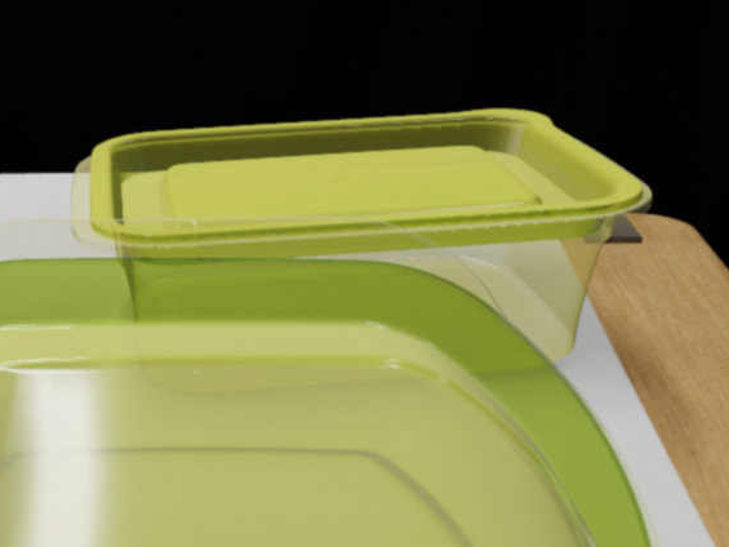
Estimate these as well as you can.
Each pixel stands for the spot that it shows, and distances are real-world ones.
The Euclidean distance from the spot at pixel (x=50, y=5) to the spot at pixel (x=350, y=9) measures 0.31 m.
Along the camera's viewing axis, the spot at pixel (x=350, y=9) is 1.20 m out.
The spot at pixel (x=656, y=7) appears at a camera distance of 1.20 m.
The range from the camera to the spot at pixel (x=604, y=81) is 1.22 m.
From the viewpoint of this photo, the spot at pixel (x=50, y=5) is 1.20 m away.
